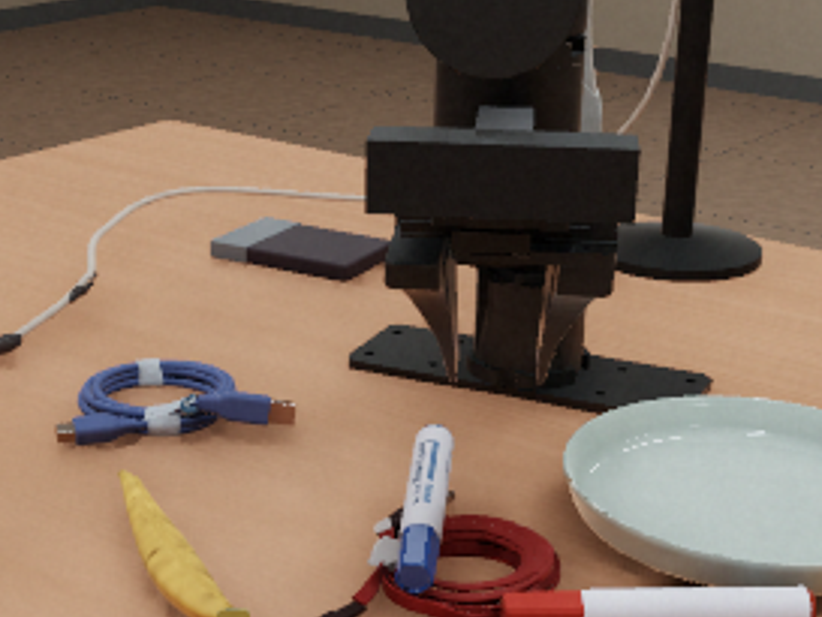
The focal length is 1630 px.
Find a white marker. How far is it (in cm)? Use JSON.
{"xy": [724, 612], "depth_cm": 65.7}
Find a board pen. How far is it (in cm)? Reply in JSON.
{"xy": [429, 501], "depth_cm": 70.8}
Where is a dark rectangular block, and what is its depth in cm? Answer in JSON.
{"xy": [299, 242], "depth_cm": 112.2}
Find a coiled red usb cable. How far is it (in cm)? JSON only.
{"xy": [507, 540], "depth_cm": 72.2}
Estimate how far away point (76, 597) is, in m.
0.69
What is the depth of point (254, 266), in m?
1.11
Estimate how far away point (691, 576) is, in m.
0.69
